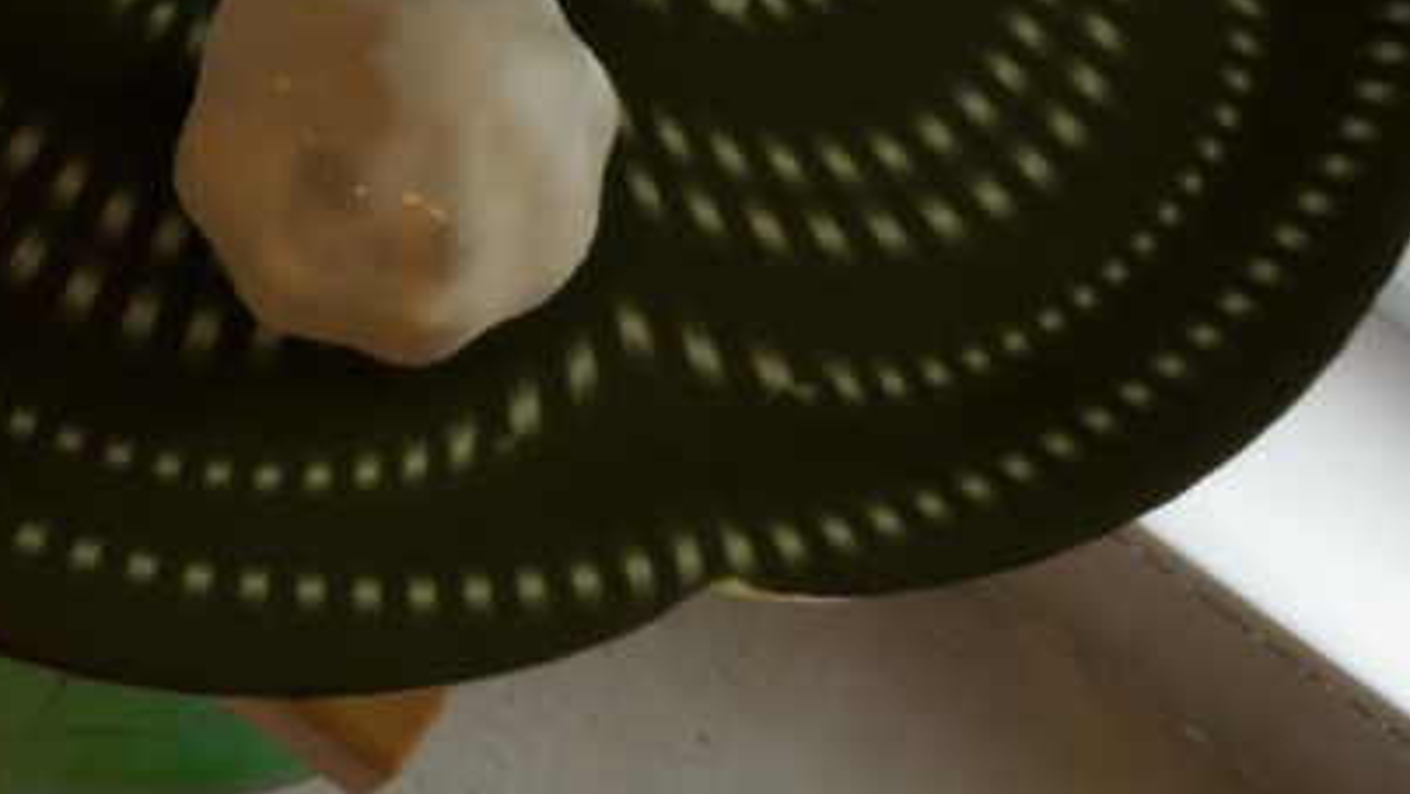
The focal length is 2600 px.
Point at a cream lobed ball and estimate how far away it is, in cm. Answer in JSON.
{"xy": [390, 211], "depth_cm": 27.3}
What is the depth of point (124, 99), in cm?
31.3
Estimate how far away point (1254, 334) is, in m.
0.325
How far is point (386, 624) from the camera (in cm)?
29.2
